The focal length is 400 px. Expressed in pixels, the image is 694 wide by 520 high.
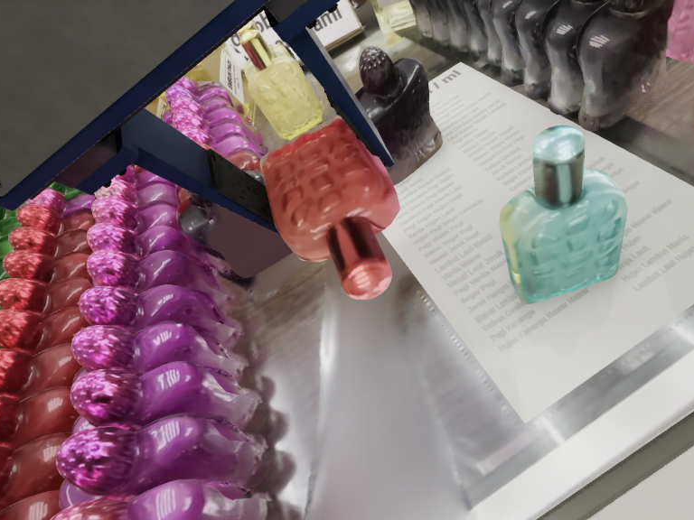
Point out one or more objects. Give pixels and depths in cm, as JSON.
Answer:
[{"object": "red perfume bottle", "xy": [345, 190], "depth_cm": 18.5}, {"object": "black bottle", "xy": [627, 38], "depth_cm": 24.4}, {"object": "teal bottle", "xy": [586, 241], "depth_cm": 19.9}]

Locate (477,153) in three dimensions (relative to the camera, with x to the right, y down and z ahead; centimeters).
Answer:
(11.3, -9.2, 33.8)

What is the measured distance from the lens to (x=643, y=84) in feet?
0.91

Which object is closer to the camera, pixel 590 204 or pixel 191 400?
pixel 590 204

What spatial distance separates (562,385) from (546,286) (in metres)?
0.06

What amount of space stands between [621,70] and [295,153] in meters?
0.23

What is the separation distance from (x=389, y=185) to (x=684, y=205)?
199mm

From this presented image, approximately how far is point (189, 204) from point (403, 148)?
0.569 ft

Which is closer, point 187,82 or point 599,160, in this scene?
point 599,160

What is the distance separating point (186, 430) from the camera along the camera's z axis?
202 millimetres

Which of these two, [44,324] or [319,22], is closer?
[44,324]

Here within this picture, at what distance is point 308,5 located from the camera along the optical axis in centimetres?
12.2

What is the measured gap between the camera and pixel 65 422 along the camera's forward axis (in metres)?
0.26

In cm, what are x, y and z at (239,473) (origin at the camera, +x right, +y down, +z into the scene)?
(-6.0, 12.1, 23.6)

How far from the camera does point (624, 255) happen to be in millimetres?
234

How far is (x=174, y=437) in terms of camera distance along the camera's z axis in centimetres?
19.8

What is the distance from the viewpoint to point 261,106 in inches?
17.48

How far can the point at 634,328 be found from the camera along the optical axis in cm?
20.9
